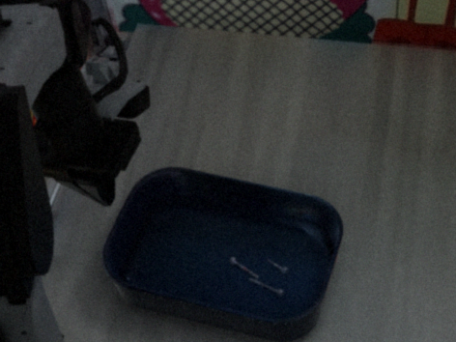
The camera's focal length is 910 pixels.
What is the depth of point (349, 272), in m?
1.026
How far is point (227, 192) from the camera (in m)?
1.053
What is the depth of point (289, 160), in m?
1.129
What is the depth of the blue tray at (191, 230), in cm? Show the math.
True size ≈ 25.3 cm
Edges: (113, 224), (332, 278)
Apparent size = sqrt((332 - 113)^2 + (278 - 224)^2) = 226 px
Distance = focal length * true size / apparent size = 910 * 25.3 / 226 = 101.9 cm
